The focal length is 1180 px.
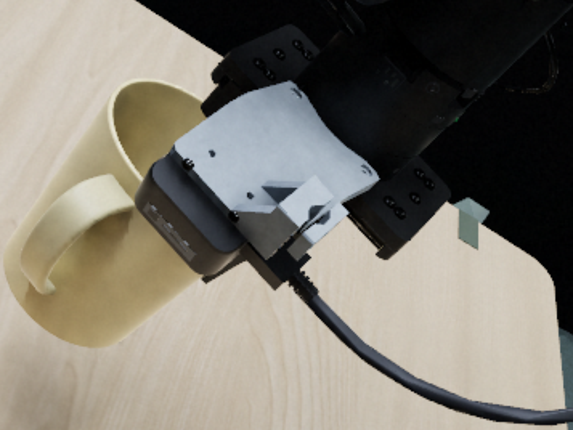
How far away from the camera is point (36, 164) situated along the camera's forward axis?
732 mm

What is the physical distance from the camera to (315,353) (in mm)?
761

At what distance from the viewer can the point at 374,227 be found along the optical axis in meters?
0.455

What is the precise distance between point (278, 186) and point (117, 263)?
0.121 meters

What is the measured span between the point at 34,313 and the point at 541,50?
153.8 cm

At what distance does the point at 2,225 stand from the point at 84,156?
19.6 cm

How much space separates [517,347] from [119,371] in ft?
1.210

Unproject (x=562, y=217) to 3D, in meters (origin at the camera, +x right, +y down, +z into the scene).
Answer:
(0.507, 0.004, 2.148)

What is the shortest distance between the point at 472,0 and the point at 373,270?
0.464 m

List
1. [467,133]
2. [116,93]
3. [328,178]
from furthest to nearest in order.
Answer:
[467,133] → [116,93] → [328,178]

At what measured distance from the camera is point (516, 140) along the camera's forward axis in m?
2.043

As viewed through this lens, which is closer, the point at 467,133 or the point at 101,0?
the point at 101,0

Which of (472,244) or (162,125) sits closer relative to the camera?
(162,125)

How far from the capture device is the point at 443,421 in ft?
2.590

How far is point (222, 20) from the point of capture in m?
1.930

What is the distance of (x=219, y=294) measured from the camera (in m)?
0.746

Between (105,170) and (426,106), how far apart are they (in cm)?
13.7

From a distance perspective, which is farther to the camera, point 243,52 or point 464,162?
point 464,162

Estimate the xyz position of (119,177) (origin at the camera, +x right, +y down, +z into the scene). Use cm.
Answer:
(-6.8, -1.5, 48.4)

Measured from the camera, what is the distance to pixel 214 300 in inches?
29.12

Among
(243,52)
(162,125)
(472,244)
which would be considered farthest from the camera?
(472,244)

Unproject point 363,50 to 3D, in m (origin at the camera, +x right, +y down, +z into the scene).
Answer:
(0.029, -0.062, 0.441)

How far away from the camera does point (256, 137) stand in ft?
1.390
